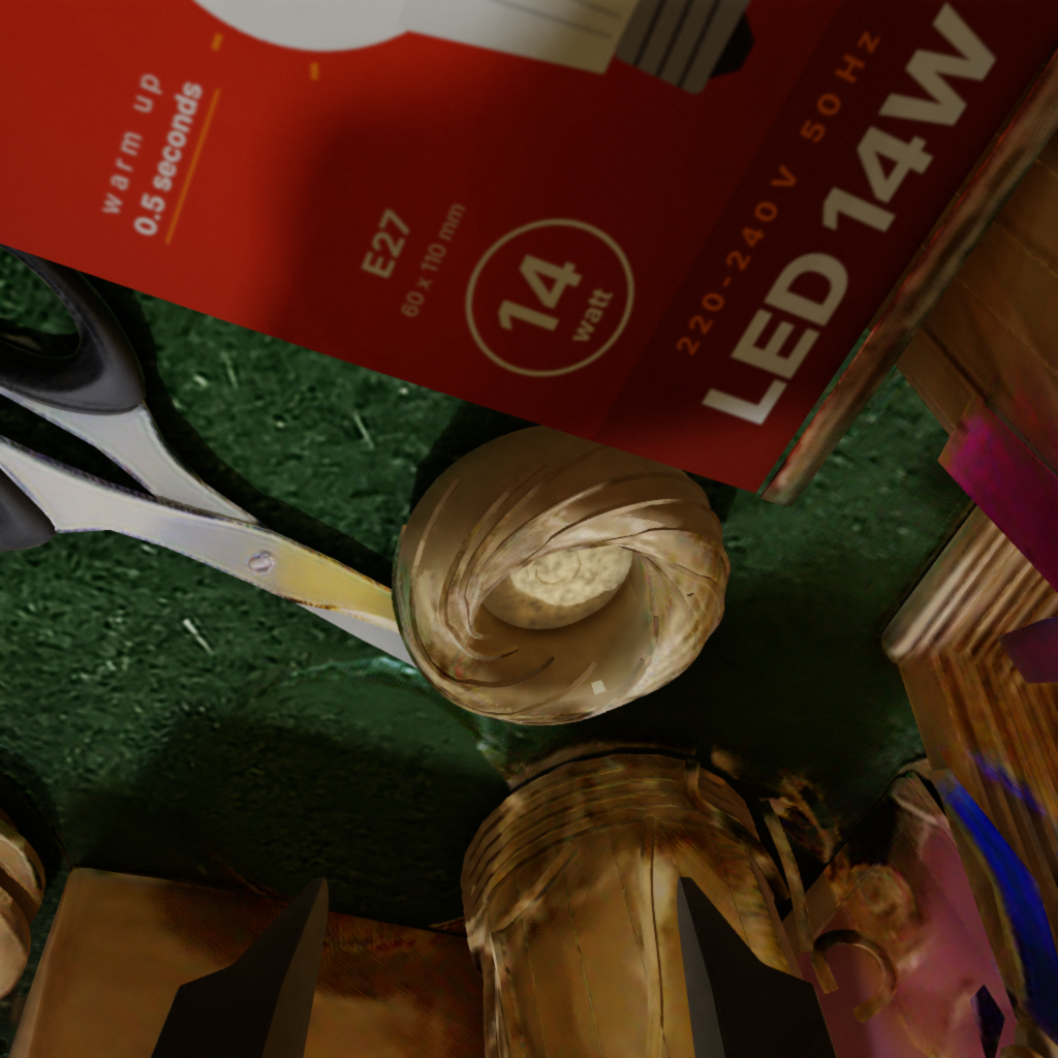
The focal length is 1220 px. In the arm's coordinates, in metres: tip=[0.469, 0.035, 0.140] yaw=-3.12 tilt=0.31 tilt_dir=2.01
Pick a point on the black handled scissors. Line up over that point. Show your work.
Black handled scissors: at (93, 396)
Where the gripper would land: (470, 652)
Error right in the picture ≈ -0.063 m
Error up in the picture ≈ 0.046 m
Picture right, in the arm's axes = (cos(yaw), sin(yaw)) = (cos(-3.12), sin(-3.12)) = (-1.000, -0.022)
Picture up, in the arm's axes = (-sin(yaw), cos(yaw)) = (0.022, -1.000)
Move = error right * picture right + error up * picture up = -0.063 * (-1.000, -0.022) + 0.046 * (0.022, -1.000) = (0.064, -0.045) m
New position = tip + move = (0.469, 0.035) + (0.064, -0.045) = (0.533, -0.010) m
Distance to move = sqrt(0.064^2 + (-0.045)^2) = 0.078 m
Lined up to begin with (within 0.02 m)? 0.078 >= 0.02, so no
